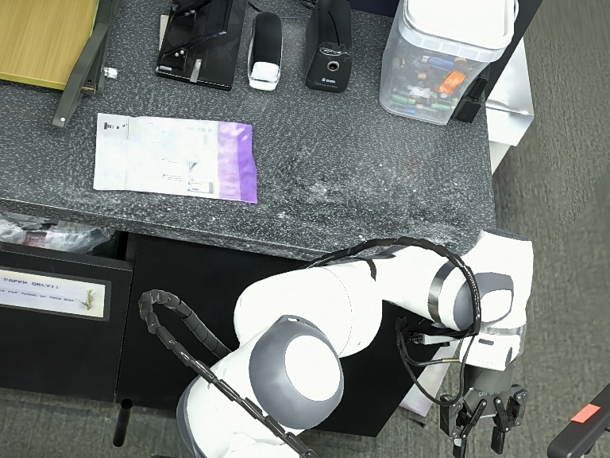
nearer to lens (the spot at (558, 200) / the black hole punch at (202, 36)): the black hole punch at (202, 36)
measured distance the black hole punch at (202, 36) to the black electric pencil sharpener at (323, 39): 0.23 m
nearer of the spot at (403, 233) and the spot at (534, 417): the spot at (403, 233)
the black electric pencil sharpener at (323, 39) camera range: 1.76 m
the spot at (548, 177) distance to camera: 3.03 m
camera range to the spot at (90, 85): 1.63 m
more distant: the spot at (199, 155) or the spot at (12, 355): the spot at (12, 355)
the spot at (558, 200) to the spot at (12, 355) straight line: 1.76 m
